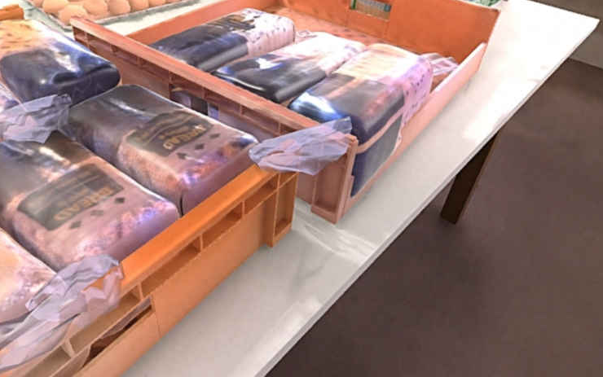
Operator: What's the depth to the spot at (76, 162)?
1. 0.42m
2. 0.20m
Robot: 1.
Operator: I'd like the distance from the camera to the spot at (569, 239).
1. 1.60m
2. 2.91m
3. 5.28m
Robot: 1.
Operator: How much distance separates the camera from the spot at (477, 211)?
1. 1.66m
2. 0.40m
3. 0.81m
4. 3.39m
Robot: 1.
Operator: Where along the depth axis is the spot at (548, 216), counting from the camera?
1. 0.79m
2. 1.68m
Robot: 2.
